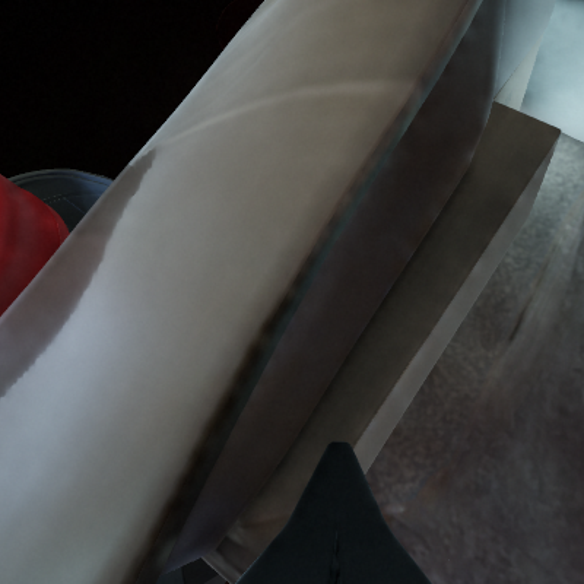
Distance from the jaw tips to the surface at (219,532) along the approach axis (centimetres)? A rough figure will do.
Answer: 24 cm
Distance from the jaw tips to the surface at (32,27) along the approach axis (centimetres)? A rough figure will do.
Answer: 35 cm
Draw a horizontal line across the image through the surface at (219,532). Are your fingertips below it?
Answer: no
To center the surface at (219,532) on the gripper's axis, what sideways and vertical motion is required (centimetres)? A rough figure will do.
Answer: 13 cm to the left and 34 cm down
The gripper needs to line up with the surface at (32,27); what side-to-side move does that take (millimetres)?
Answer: 249 mm to the left
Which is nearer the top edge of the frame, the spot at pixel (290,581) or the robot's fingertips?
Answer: the robot's fingertips
